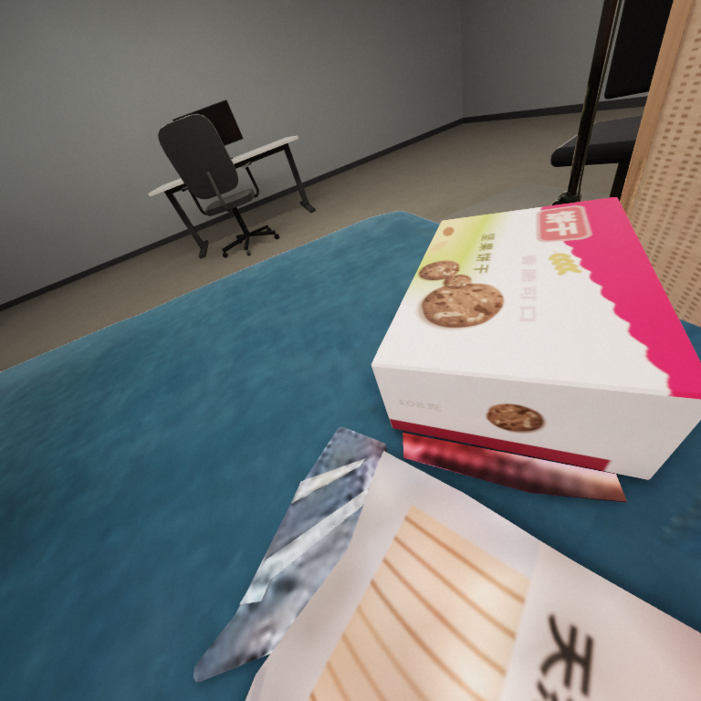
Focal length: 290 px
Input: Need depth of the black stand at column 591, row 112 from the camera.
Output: The black stand at column 591, row 112 sits about 0.502 m away.
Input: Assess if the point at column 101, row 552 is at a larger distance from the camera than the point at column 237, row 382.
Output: No.
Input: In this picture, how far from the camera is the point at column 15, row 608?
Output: Estimated at 0.140 m.
